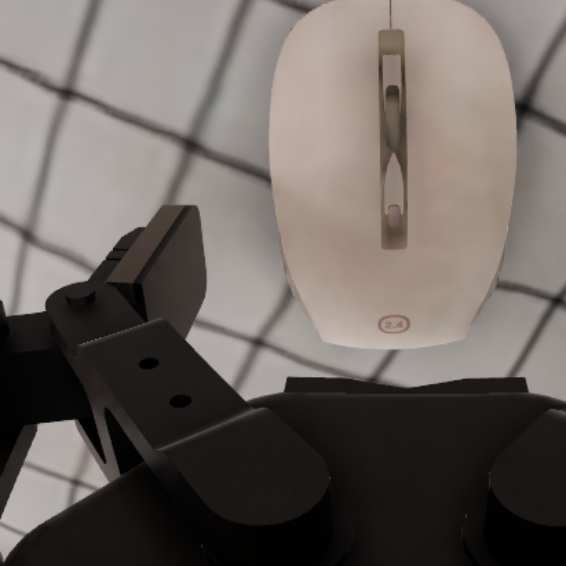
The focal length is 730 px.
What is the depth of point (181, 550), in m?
0.062
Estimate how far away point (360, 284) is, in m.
0.168
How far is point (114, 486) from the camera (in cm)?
7.0
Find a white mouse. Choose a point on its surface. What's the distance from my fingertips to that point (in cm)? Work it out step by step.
Where the fingertips would meet: at (403, 236), depth ≈ 15.6 cm
White mouse: at (422, 119), depth ≈ 16.1 cm
Ahead = object depth − fingertip depth = 16.1 − 15.6 = 0.5 cm
Right of the fingertips ≈ 0.4 cm
Down from the fingertips ≈ -2.6 cm
Total distance = √(ahead² + right² + down²) = √(0.5² + 0.4² + (-2.6)²) = 2.7 cm
